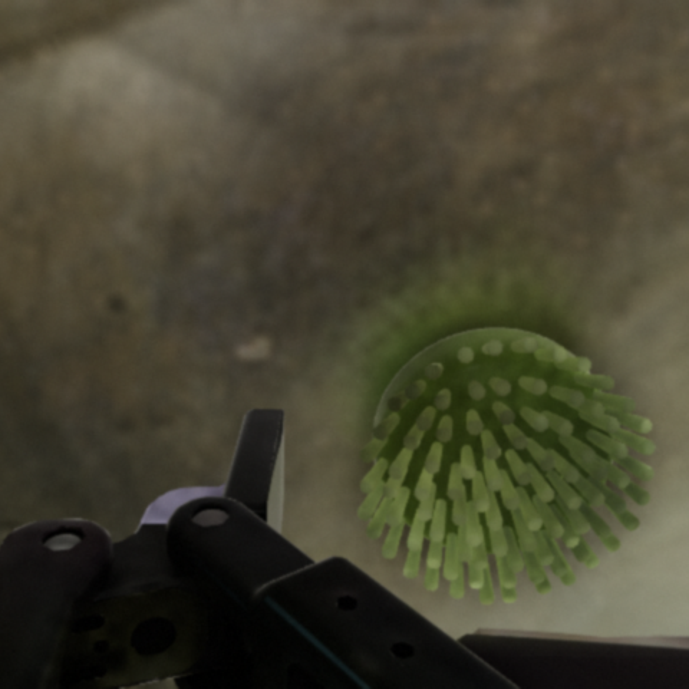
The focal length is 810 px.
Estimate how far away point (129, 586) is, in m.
0.10
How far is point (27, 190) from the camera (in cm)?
17.5
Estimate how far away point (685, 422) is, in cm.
19.8
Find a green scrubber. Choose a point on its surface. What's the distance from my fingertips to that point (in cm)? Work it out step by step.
Where the fingertips would meet: pixel (491, 434), depth ≈ 16.9 cm
Green scrubber: pixel (475, 448), depth ≈ 17.0 cm
Forward = object depth − fingertip depth = 17.0 − 16.9 = 0.1 cm
Right of the fingertips ≈ -0.3 cm
Down from the fingertips ≈ 0.3 cm
Total distance = √(forward² + right² + down²) = √(0.1² + (-0.3)² + 0.3²) = 0.4 cm
